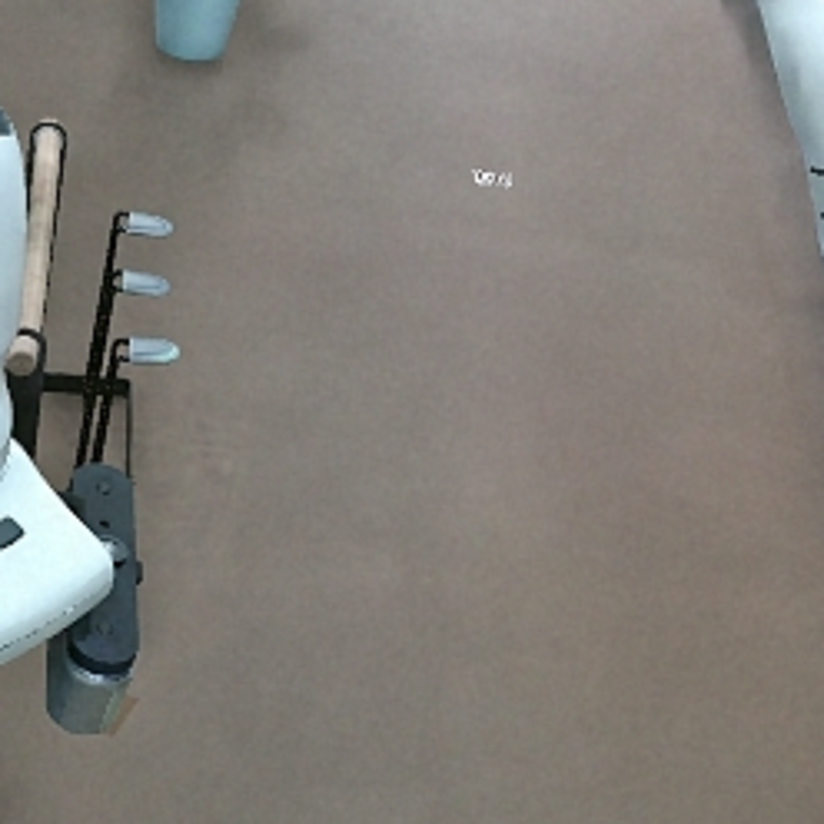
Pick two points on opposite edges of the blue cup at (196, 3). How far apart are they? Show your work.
Physical size: about 6.7 cm
Endpoints: (156, 3), (238, 3)
Size in pixels = 238 - 156 = 82 px
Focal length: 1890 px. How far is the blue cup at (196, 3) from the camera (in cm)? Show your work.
Depth = focal length * physical size / size in pixels = 1890 * 6.7 / 82 = 154.4 cm
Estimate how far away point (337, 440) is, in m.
1.179
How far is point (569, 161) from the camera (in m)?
1.620
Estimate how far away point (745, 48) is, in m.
1.956
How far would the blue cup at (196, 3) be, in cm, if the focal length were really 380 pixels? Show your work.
Depth = focal length * physical size / size in pixels = 380 * 6.7 / 82 = 31.0 cm
